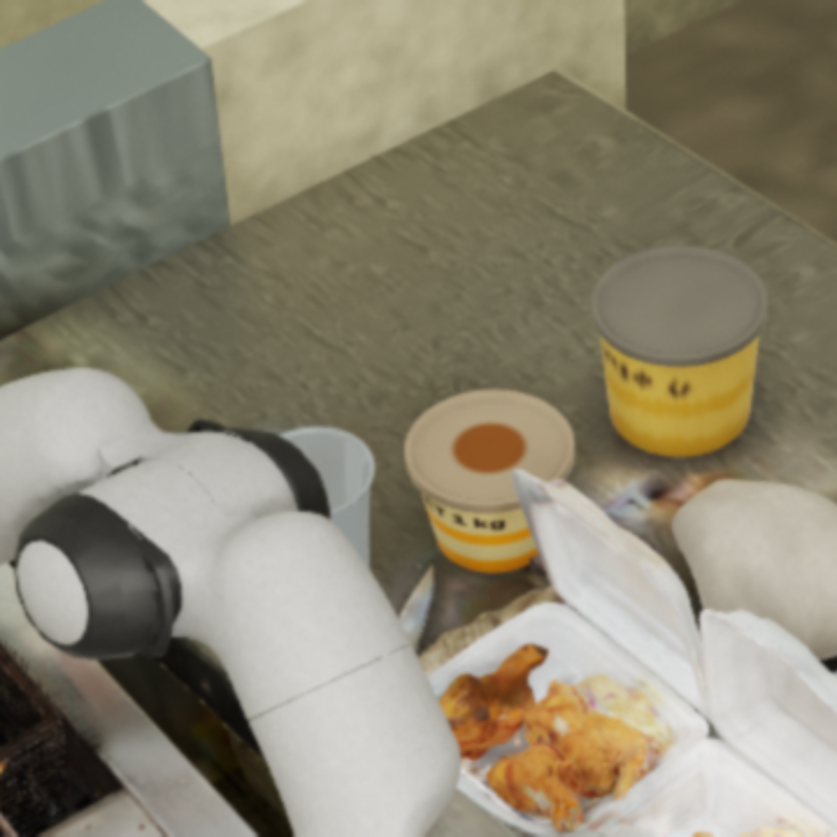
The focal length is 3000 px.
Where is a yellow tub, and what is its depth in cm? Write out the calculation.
Position in the image: (675, 335)
Endpoints: (678, 246), (678, 458)
Size in pixels = 458 - 246 = 212 px
Actual size ~ 18.7 cm
Distance from the camera = focal length * actual size / size in pixels = 3000 * 18.7 / 212 = 264.6 cm
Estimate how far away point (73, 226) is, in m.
2.803
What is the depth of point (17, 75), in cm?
279.9
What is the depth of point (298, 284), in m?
2.852
